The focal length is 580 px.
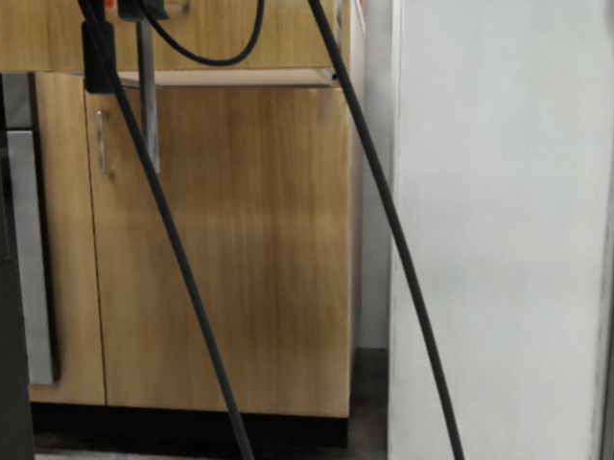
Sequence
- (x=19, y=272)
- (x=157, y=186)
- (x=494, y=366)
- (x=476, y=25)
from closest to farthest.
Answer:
(x=157, y=186) < (x=476, y=25) < (x=494, y=366) < (x=19, y=272)

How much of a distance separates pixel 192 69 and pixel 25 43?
21.0 cm

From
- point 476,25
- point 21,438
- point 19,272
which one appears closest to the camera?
point 21,438

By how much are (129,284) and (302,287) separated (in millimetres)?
313

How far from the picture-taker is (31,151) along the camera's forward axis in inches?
39.25

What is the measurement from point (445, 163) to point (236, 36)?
0.309 meters

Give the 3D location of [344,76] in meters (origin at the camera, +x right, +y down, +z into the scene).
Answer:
(0.022, -0.087, 0.325)

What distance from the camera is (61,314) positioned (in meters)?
1.073

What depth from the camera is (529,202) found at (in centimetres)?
74.8

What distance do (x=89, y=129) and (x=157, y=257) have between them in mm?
248

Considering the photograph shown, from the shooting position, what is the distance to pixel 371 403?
1312mm

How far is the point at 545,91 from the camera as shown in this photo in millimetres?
724

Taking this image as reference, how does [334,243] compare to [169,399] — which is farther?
[169,399]

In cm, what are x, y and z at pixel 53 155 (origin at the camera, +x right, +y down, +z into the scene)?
(-44.4, -13.0, 102.2)

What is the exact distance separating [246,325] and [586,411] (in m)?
0.558

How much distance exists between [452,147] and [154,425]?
0.832 m

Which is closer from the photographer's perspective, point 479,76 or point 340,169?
point 479,76

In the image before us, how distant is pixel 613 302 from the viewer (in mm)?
749

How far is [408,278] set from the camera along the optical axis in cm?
33.8

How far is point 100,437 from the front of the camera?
3.895 feet

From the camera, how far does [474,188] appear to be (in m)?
0.754

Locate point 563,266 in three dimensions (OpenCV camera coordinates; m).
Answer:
(0.341, 0.049, 0.755)

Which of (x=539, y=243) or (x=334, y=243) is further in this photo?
(x=334, y=243)
